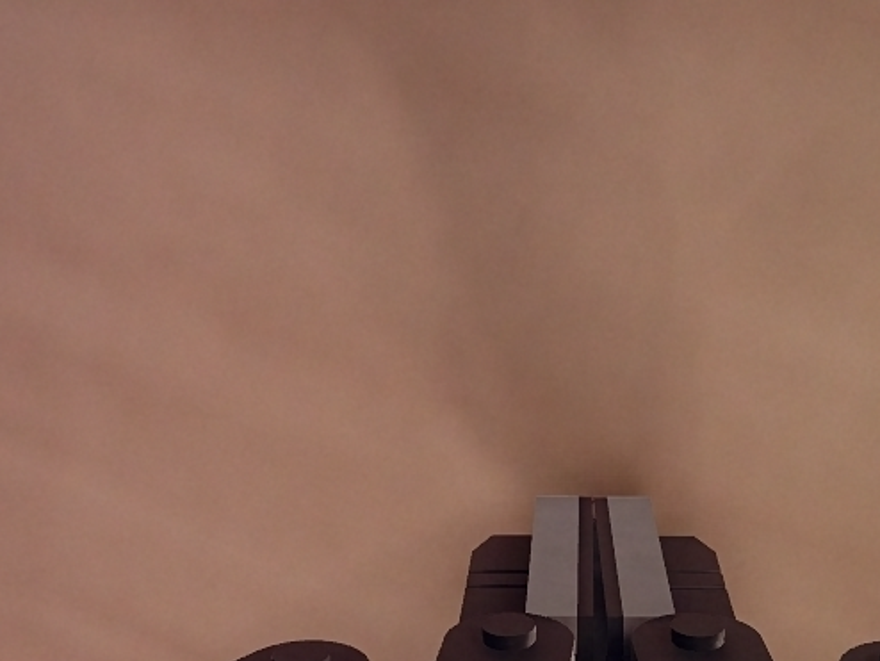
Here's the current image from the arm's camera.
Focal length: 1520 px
Where is point (211, 116) left-right relative to the gripper fingers, and how far, in cm? Round it.
left by 5
Suppose you drive the end effector forward by 1 cm. Would you still come up short of point (407, 521)?
yep
Are you pointing at point (407, 521) closely enough that the miss is under 1 cm?
nope
In the camera on the hand, point (211, 116) is how much up or down from the gripper center line, in cm? Round it.
up by 5
